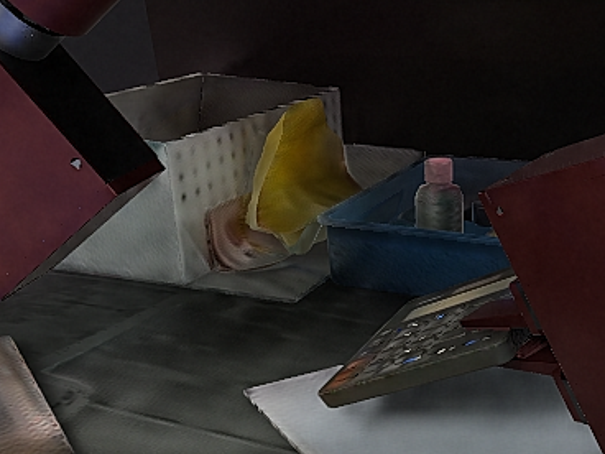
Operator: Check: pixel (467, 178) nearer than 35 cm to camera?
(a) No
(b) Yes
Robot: (a) No
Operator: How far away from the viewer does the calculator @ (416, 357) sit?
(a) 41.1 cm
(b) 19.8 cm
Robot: (a) 41.1 cm
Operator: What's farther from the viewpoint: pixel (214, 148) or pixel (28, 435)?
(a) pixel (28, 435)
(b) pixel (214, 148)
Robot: (b) pixel (214, 148)
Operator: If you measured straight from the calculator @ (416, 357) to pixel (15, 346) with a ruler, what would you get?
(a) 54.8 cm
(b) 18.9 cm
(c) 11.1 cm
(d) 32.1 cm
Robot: (d) 32.1 cm
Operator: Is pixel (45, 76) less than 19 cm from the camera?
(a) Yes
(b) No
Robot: (b) No
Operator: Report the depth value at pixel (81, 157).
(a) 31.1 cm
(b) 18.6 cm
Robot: (a) 31.1 cm
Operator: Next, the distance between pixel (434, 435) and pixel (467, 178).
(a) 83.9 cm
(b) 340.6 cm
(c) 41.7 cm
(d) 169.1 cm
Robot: (c) 41.7 cm
